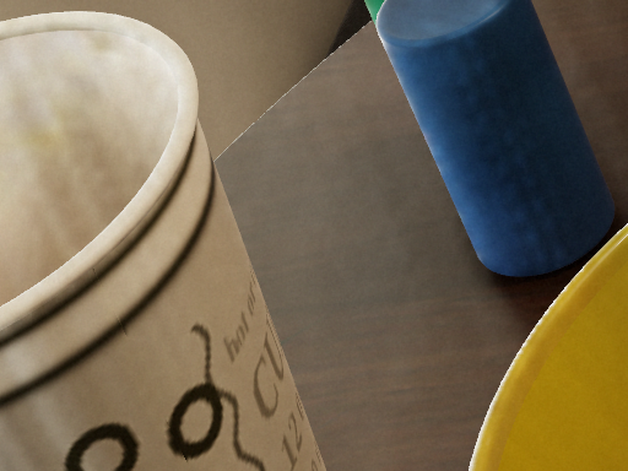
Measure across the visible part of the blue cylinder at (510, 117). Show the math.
Actual size ≈ 2.8 cm
Edge pixels: (431, 152), (569, 93)
Apparent size = √((569 - 431)² + (152 - 93)²) = 150 px
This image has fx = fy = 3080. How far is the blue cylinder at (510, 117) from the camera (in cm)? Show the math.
Depth = focal length · actual size / apparent size = 3080 · 2.8 / 150 = 57.5 cm
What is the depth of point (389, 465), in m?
0.576
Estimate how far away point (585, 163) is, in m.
0.595
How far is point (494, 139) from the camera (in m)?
0.582
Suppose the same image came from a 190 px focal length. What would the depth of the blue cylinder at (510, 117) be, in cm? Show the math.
Depth = focal length · actual size / apparent size = 190 · 2.8 / 150 = 3.5 cm
